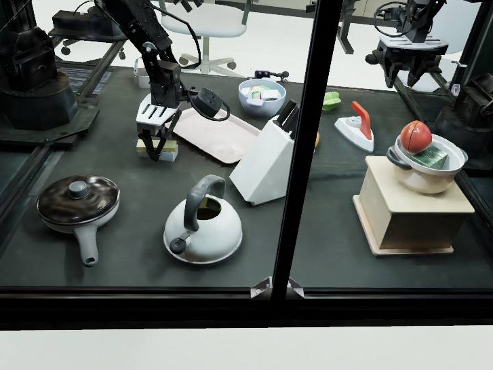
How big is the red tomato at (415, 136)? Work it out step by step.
True size: about 5.3 cm
Edges: (402, 146), (428, 128)
Size in pixels = sqrt((428 - 402)^2 + (146 - 128)^2) = 32 px
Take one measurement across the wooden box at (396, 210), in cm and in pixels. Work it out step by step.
True size: about 20.1 cm
Edges: (353, 196), (457, 232)
Size in pixels = sqrt((457 - 353)^2 + (232 - 196)^2) = 110 px
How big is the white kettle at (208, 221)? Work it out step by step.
True size: about 11.9 cm
Edges: (163, 239), (235, 211)
Size in pixels = sqrt((235 - 163)^2 + (239 - 211)^2) = 77 px
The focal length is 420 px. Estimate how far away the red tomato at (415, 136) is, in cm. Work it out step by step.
Distance = focal length * true size / size in pixels = 420 * 5.3 / 32 = 69.6 cm
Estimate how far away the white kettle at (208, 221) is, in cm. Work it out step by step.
Distance = focal length * true size / size in pixels = 420 * 11.9 / 77 = 64.9 cm
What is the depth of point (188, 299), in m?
0.574
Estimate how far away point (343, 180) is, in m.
0.871
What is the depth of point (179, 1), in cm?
125.8
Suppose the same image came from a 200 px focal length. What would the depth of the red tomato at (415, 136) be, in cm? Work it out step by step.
Distance = focal length * true size / size in pixels = 200 * 5.3 / 32 = 33.1 cm
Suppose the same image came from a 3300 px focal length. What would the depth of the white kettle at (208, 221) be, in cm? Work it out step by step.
Distance = focal length * true size / size in pixels = 3300 * 11.9 / 77 = 510.0 cm
